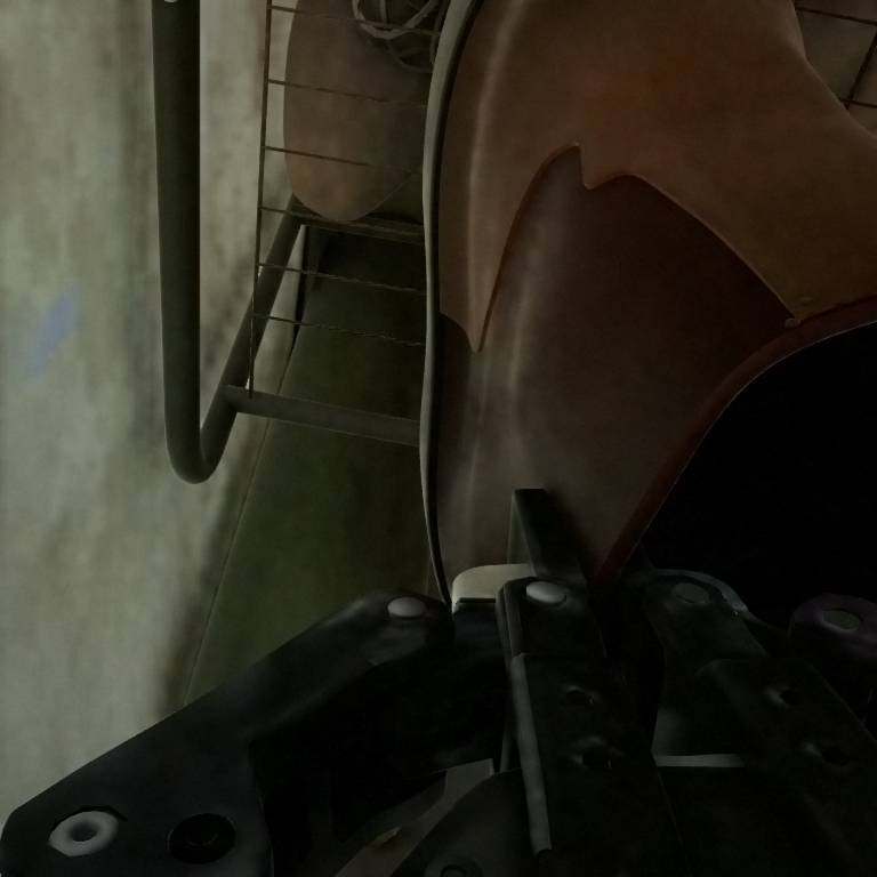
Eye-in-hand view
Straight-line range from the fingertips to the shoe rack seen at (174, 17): 19.2 centimeters.
